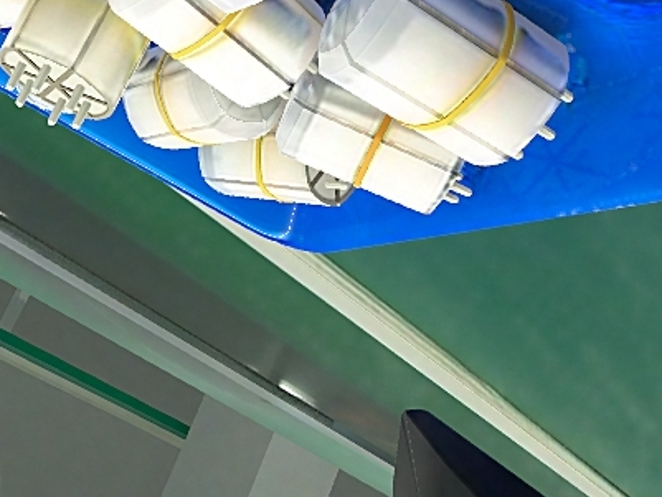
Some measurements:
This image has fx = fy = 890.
Let me know the depth of the spot at pixel (472, 492).
91 mm
Let me know the depth of the spot at pixel (410, 496).
113 mm
Let me know the depth of the spot at pixel (225, 53).
246 mm
Let me know the depth of the spot at pixel (403, 32).
219 mm
Let me know the depth of the spot at pixel (245, 190).
345 mm
Let me know the depth of the spot at pixel (321, 184).
327 mm
Depth to the spot at pixel (583, 195), please.
279 mm
Measure the spot at pixel (583, 195) to the spot at pixel (403, 32), straight line.
90 mm
